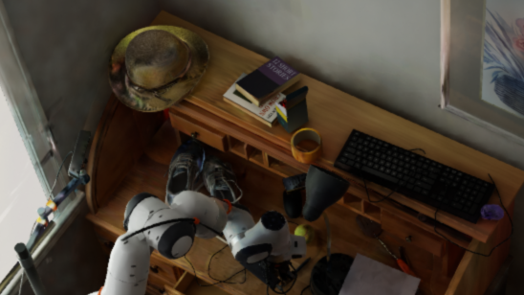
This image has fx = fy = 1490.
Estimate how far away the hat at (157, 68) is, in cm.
462.2
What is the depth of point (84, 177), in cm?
441.3
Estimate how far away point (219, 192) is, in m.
4.741
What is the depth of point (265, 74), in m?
4.415
